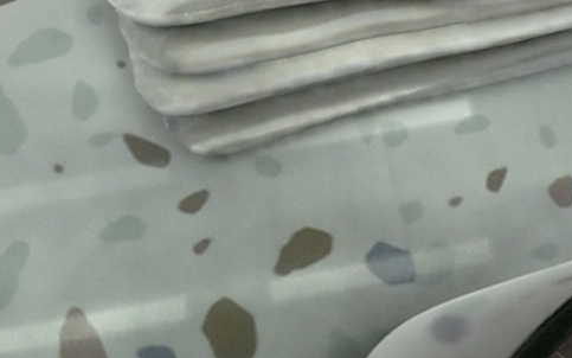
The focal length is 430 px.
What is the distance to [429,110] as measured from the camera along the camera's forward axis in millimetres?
137

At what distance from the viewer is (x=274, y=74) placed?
121mm

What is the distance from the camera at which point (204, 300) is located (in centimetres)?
11.9

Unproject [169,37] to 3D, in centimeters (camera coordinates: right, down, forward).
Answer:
(-3.0, -3.6, 12.2)

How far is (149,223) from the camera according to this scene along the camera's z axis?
128mm

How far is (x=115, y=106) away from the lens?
141 millimetres

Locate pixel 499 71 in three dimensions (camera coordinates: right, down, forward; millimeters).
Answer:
(67, -32, 135)

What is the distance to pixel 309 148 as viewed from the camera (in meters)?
0.13

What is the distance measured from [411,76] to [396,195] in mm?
37

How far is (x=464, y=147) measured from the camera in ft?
0.43

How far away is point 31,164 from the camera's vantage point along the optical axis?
136 millimetres

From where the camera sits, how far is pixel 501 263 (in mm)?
119

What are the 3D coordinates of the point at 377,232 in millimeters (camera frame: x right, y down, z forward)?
(28, 17, 124)

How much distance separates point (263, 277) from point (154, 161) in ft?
0.16

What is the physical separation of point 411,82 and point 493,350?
0.359ft
